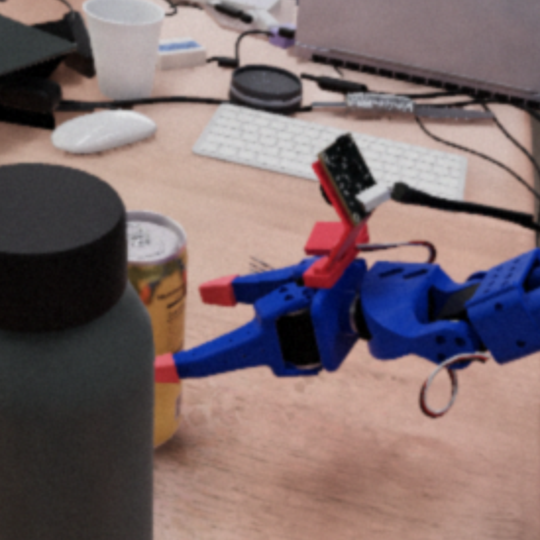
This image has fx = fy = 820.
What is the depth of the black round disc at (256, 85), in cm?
89.9
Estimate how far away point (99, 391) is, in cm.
26.2
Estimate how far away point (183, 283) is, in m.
0.447
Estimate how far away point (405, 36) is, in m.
1.003
